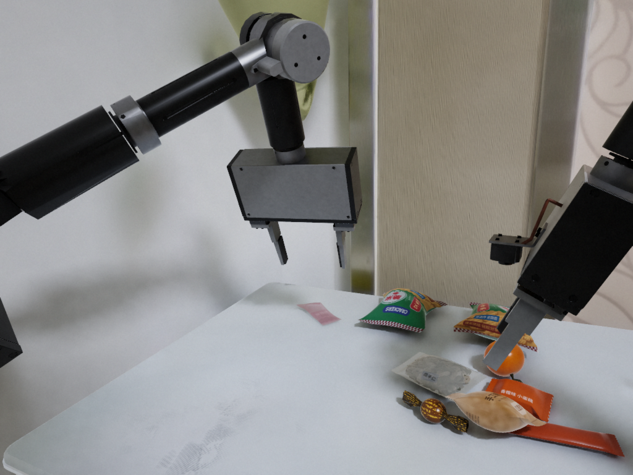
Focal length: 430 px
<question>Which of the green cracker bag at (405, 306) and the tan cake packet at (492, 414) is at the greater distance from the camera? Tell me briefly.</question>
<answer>The green cracker bag is more distant.</answer>
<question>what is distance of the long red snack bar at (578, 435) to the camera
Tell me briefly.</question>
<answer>The long red snack bar at (578, 435) sits about 40.9 cm away.</answer>
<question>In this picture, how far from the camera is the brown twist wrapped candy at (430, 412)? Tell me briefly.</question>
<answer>Maybe 44.0 cm.</answer>
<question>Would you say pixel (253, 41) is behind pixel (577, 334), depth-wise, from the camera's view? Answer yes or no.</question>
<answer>no</answer>
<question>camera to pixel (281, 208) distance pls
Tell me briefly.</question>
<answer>I'd estimate 53.7 cm.</answer>
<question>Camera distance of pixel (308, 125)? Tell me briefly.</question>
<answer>The camera is 94.8 cm from pixel (308, 125).</answer>
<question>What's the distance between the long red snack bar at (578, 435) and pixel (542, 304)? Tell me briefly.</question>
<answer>Somewhere around 18.7 cm.</answer>
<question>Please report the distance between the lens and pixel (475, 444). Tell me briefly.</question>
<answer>The depth is 41.8 cm.</answer>
